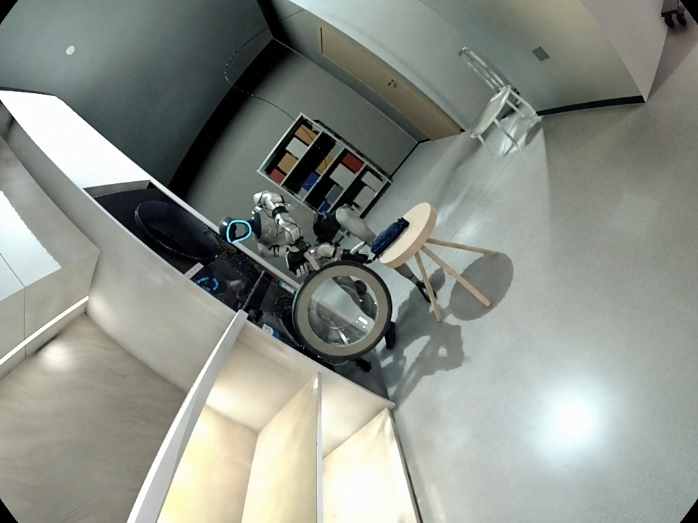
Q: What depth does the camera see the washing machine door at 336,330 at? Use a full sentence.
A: The washing machine door at 336,330 appears at a camera distance of 4.1 ft.
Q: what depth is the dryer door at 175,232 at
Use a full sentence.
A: In this image, the depth of the dryer door at 175,232 is roughly 3.8 ft.
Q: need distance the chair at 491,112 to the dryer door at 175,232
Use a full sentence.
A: The vector from the chair at 491,112 to the dryer door at 175,232 has a length of 6.7 ft.
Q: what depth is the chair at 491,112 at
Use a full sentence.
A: The chair at 491,112 is at a depth of 5.4 ft.
